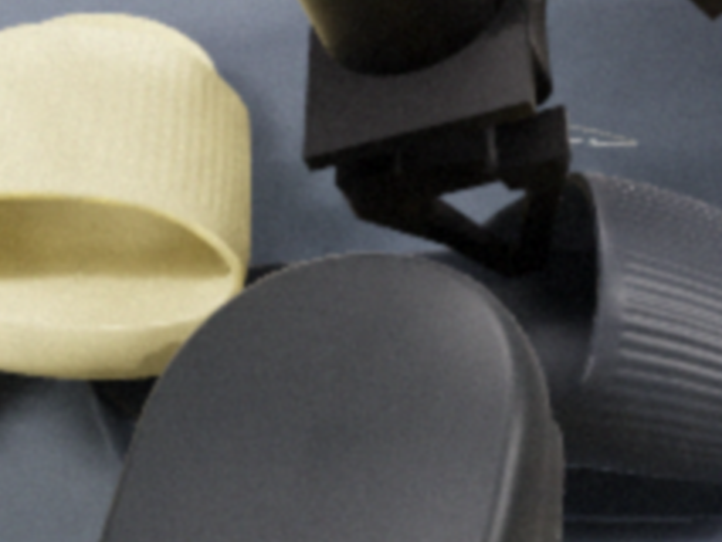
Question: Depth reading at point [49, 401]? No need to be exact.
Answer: Around 20 inches.

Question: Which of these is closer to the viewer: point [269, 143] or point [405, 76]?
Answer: Point [405, 76].

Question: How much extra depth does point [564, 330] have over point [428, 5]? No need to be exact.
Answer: Around 4 inches.

